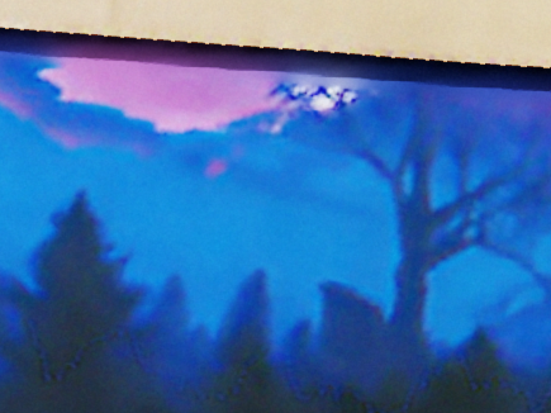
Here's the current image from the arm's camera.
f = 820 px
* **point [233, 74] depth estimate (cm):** 37.8
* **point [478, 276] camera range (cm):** 38.8
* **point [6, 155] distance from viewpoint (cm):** 37.5
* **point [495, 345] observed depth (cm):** 39.0
